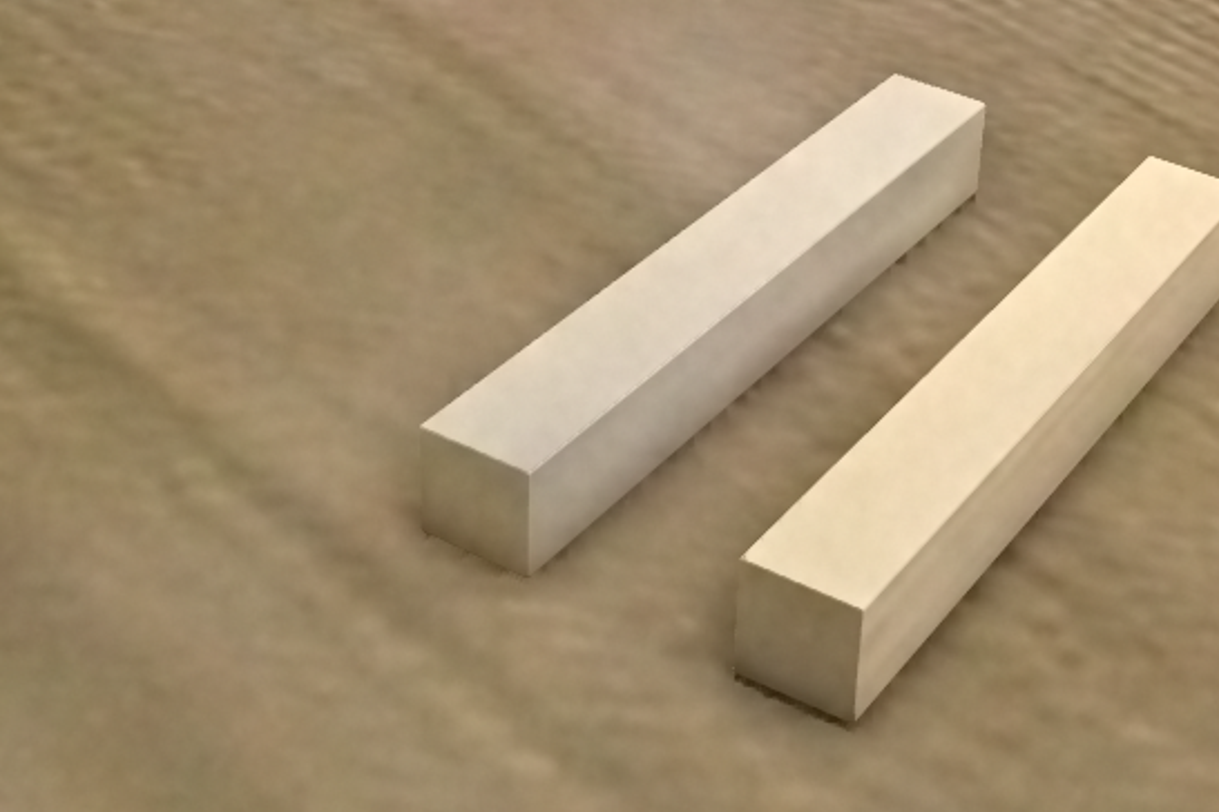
How wide is the square wooden stick @ (570, 400), so I know how far to open the claw? (Unit: inches)
=> 0.5 in
What's the 3D distance the square wooden stick @ (570, 400) to the light wooden square stick @ (874, 511)? (Unit: inches)
=> 1.0 in
